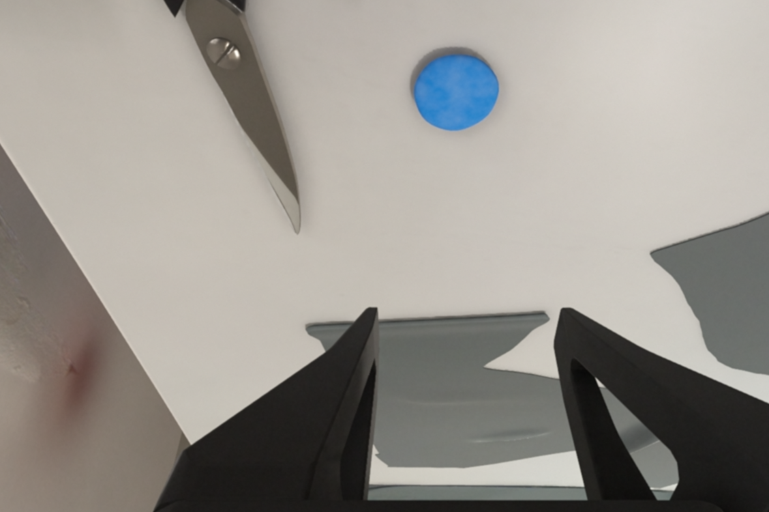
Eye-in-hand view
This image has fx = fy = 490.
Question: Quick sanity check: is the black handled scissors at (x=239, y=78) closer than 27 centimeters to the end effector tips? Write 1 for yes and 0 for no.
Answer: 1

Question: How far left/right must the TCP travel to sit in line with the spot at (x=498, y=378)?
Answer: Relative to the jaws, the side-to-side position of the spot at (x=498, y=378) is 6.1 centimeters to the right.

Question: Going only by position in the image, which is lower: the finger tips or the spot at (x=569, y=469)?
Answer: In the image, the spot at (x=569, y=469) appears lower than the finger tips.

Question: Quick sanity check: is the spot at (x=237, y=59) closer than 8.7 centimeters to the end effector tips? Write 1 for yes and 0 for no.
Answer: 0

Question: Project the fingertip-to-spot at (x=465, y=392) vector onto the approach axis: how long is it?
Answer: Along where the gripper points, the separation between its tips and the spot at (x=465, y=392) is 21.2 centimeters.

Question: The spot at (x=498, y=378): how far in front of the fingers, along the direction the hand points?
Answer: Counting only the direction the gripper points, the spot at (x=498, y=378) is ahead of the jaw tips by 20.0 centimeters.

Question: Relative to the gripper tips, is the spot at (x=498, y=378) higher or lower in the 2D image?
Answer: The spot at (x=498, y=378) is lower in the 2D image.

